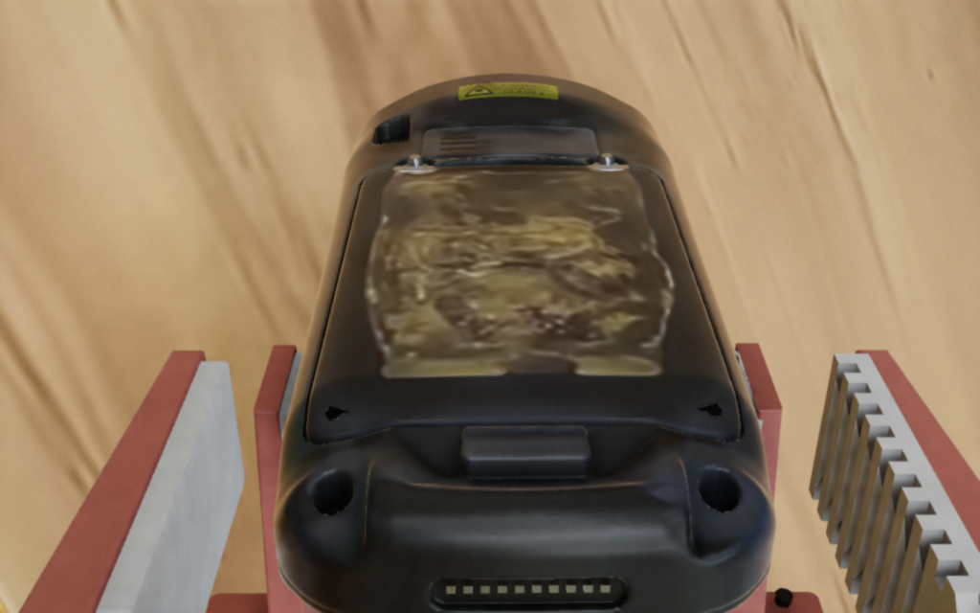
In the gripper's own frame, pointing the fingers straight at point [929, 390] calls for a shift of 13.8 cm right and 12.3 cm down.
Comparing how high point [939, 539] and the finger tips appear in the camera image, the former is lower.
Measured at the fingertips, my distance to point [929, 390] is 26.3 cm.
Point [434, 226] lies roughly 6.8 cm from the fingertips.
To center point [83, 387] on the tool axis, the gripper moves 13.6 cm left and 12.1 cm down.
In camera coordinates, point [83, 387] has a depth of 35.3 cm.
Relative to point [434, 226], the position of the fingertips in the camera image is lower.
